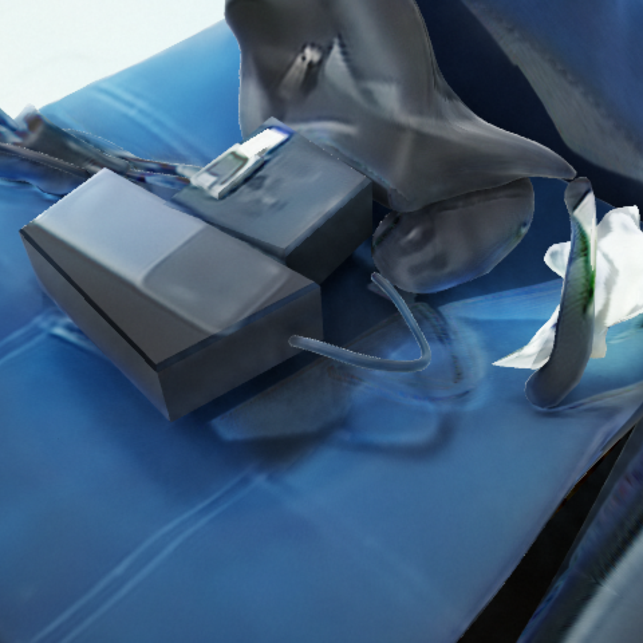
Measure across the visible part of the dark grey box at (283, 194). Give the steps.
True size ≈ 9.5 cm
Opposite edges: (215, 159), (367, 238)
Size in pixels = √((367 − 215)² + (238 − 159)²) = 171 px
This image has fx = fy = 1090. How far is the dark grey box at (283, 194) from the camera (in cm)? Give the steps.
Depth = focal length × true size / size in pixels = 1090 × 9.5 / 171 = 60.6 cm
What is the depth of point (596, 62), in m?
0.66
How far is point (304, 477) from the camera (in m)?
0.54
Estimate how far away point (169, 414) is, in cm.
54.1
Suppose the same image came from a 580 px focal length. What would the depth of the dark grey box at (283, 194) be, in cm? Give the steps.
Depth = focal length × true size / size in pixels = 580 × 9.5 / 171 = 32.2 cm
